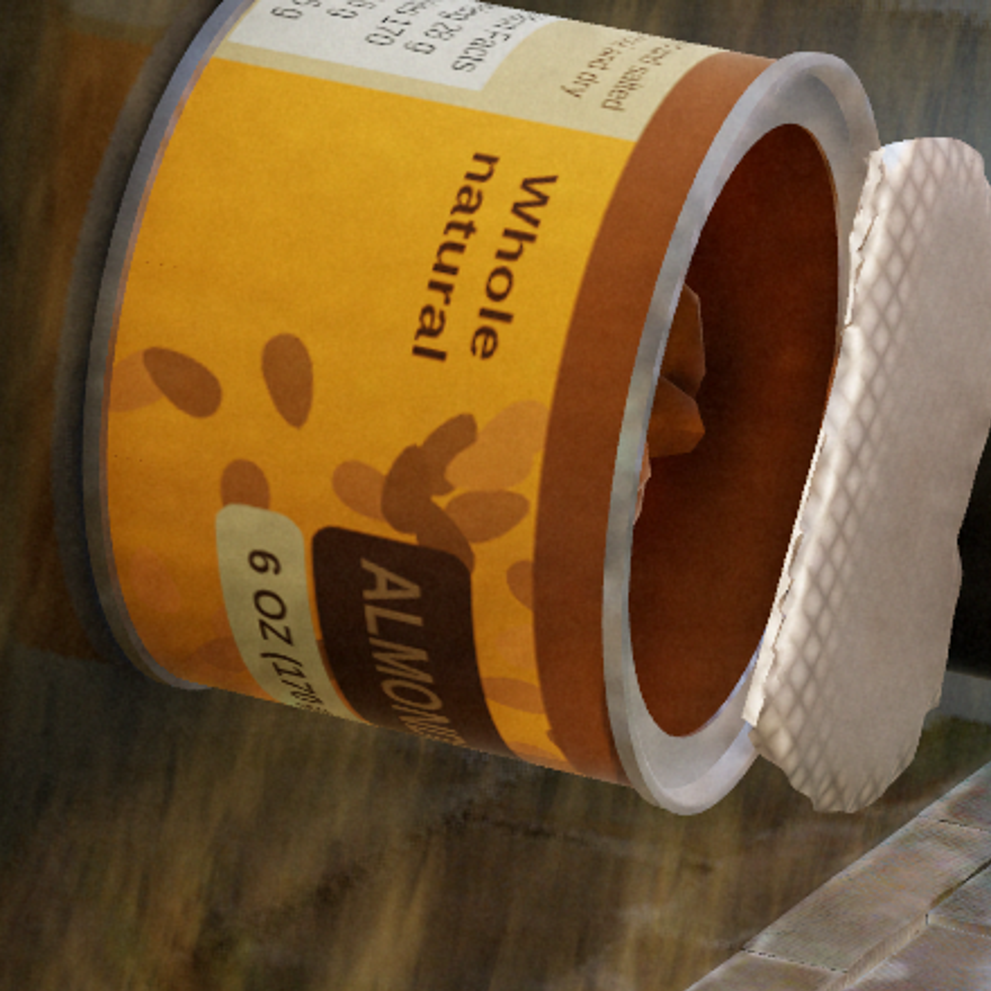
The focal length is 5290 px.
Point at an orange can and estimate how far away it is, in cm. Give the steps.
Position in the image: (449, 514)
Opposite edges: (471, 749), (607, 27)
Apparent size = sqrt((607 - 471)^2 + (749 - 27)^2) = 735 px
Physical size: about 8.0 cm
Depth = focal length * physical size / apparent size = 5290 * 8.0 / 735 = 57.6 cm
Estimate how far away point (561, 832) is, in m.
0.753
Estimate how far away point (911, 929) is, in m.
0.882
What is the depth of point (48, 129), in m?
0.546
